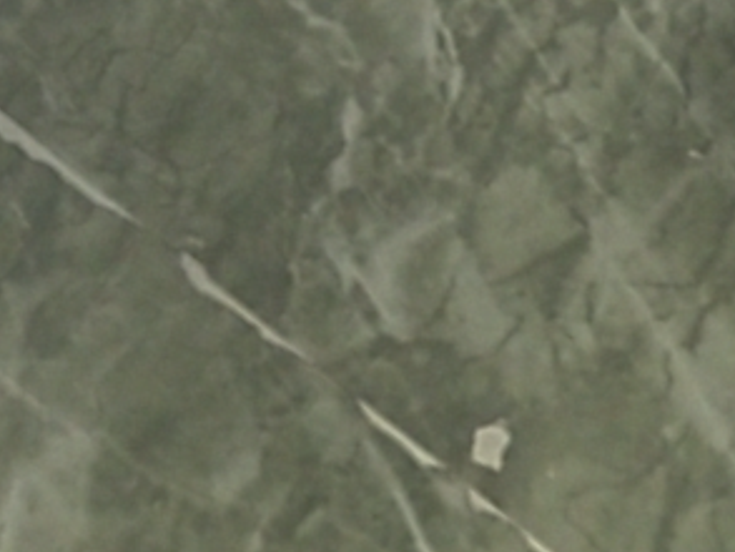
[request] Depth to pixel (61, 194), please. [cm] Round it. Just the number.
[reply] 23
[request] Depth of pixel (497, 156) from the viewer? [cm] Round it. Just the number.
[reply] 24
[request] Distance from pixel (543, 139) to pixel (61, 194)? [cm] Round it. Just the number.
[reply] 9
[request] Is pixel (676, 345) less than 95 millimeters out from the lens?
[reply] No
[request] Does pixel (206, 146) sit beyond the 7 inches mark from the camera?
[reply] Yes
